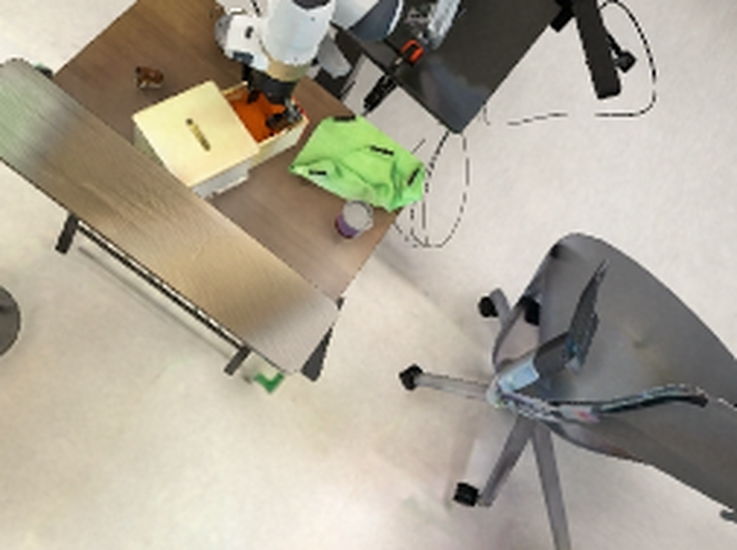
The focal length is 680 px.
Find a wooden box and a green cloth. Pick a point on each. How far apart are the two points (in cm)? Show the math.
Wooden box: at (167, 129), depth ≈ 110.1 cm
Green cloth: at (385, 167), depth ≈ 133.8 cm
Difference across the image ≈ 35.8 cm
Depth difference = 133.8 - 110.1 = 23.7 cm
Total distance = √(difference across the image² + depth difference²) = √(35.8² + 23.7²) = 42.9 cm
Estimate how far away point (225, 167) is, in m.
1.120
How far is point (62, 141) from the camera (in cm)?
102.2
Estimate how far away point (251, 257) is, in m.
1.079
